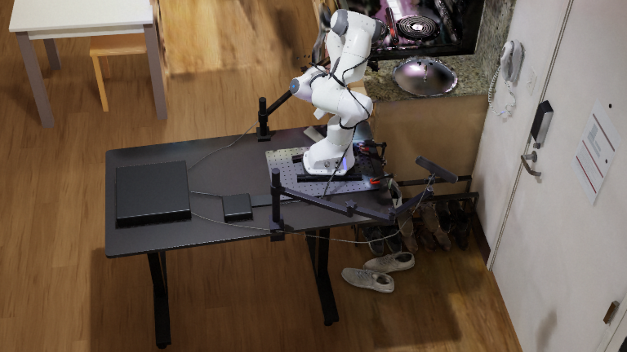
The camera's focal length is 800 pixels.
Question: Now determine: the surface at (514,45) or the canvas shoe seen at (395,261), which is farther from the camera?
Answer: The canvas shoe seen at (395,261) is further.

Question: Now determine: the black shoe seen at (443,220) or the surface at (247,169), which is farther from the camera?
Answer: The black shoe seen at (443,220) is further.

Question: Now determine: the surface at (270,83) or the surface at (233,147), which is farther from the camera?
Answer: The surface at (270,83) is further.

